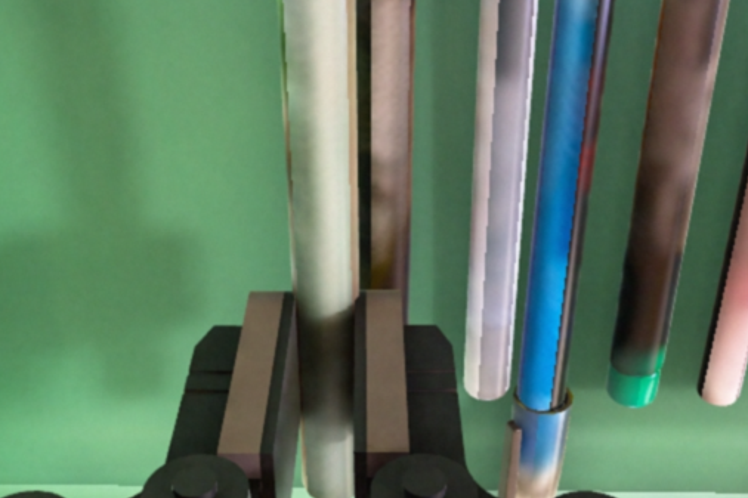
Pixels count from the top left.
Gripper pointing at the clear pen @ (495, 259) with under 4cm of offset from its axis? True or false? true
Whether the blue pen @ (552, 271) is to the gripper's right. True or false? true
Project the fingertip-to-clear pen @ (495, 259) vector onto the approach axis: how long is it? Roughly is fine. 3cm more.
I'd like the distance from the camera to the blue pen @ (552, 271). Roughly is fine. I'd estimate 19cm.
